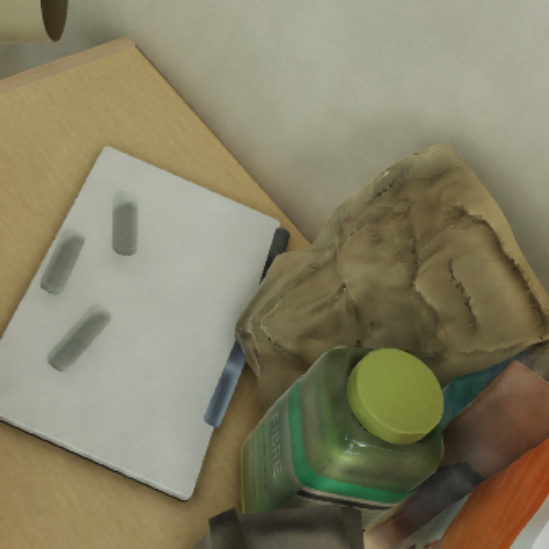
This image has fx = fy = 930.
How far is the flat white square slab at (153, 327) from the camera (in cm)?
79.8
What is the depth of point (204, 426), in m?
0.747
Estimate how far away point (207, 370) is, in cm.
77.8
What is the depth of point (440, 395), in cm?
59.8
